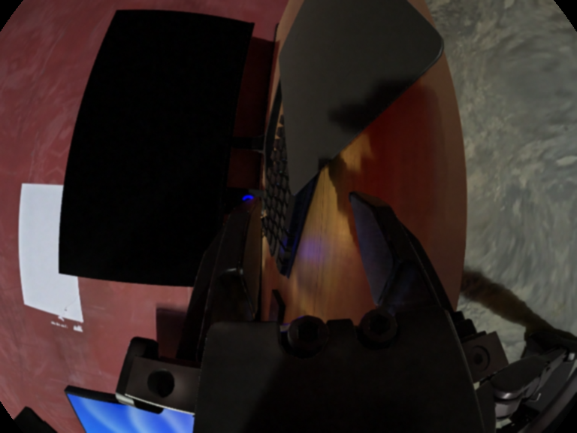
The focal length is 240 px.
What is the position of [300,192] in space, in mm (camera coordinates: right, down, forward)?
(14, -27, 264)

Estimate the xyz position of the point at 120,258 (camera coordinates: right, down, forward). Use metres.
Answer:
(-0.323, 0.080, 0.369)

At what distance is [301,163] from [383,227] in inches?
7.04

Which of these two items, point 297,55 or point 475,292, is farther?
point 475,292

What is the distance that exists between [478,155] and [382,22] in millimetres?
845

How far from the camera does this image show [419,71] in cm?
9.5

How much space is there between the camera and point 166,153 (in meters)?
0.410

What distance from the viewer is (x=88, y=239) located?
0.343 m

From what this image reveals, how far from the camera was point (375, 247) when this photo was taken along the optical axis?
74mm

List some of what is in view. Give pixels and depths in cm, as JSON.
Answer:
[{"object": "monitor", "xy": [172, 115], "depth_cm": 40.9}]

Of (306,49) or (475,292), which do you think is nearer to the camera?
(306,49)

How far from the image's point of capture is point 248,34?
1.425ft

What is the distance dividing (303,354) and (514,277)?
88.0 centimetres

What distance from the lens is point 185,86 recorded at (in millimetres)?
412

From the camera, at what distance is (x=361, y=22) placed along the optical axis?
0.438 feet

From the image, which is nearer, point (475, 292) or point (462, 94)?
point (475, 292)

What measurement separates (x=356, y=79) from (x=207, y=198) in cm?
36.9

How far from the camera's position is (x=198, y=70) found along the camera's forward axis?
416 mm
